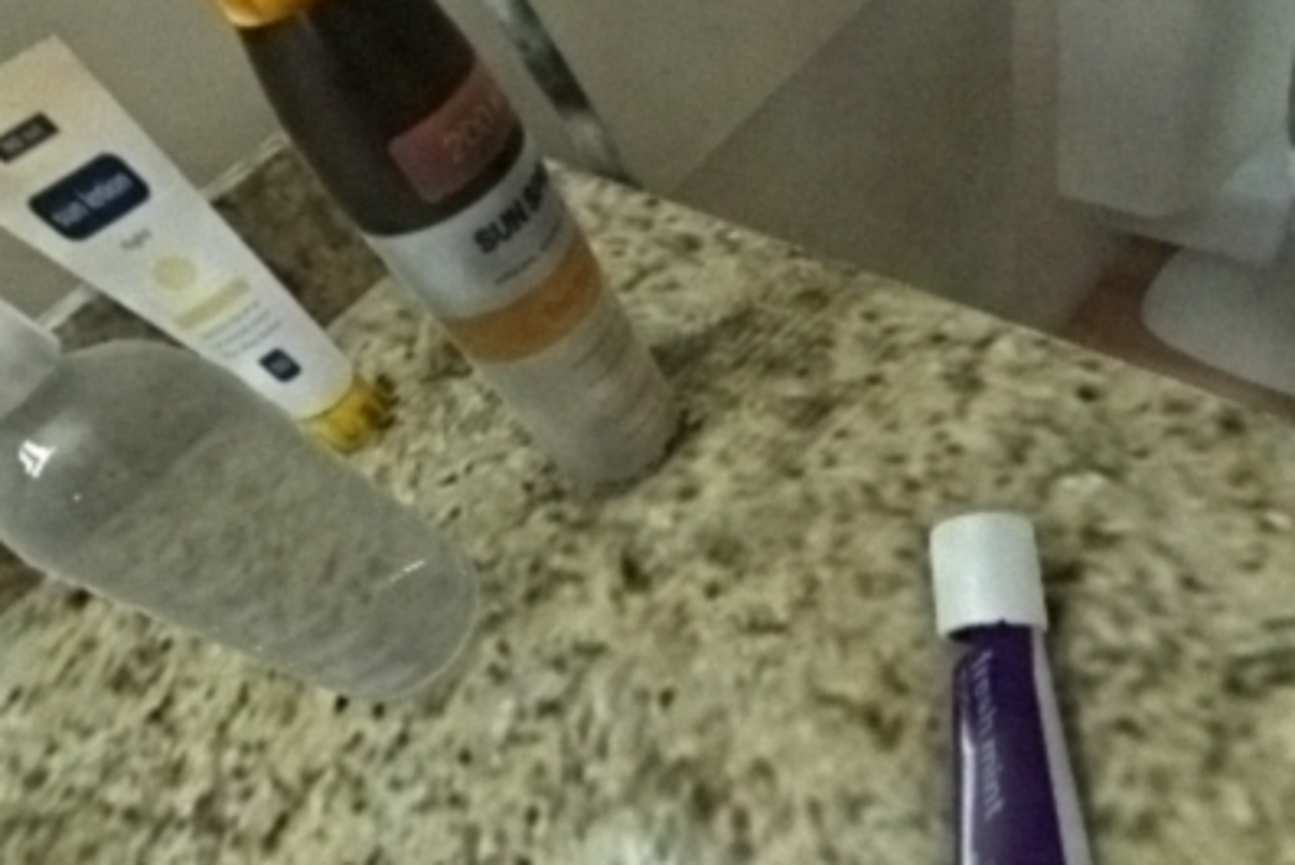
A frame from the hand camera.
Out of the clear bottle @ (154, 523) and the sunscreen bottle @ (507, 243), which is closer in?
The clear bottle sits closer.
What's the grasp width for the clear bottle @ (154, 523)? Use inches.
That'd be about 2.4 inches.
